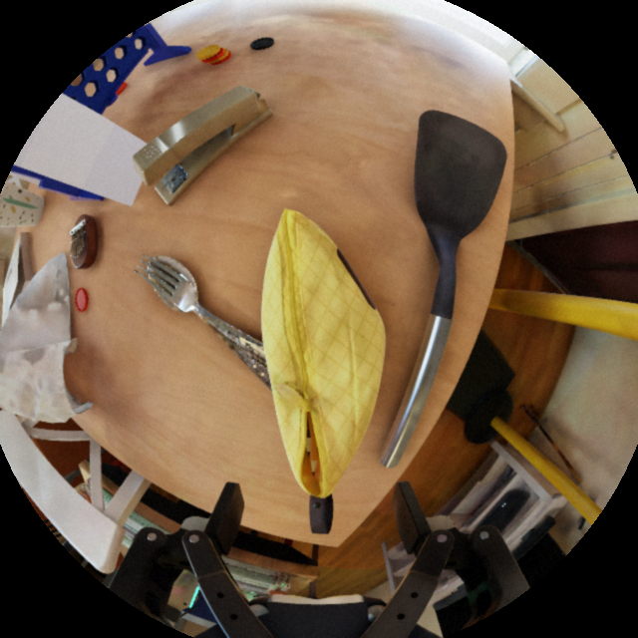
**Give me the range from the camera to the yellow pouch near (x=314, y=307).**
144mm

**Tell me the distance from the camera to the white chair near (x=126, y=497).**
217mm

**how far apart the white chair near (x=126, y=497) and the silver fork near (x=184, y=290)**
387mm

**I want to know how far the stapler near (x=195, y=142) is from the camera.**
142mm

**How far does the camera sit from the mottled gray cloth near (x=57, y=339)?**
175mm

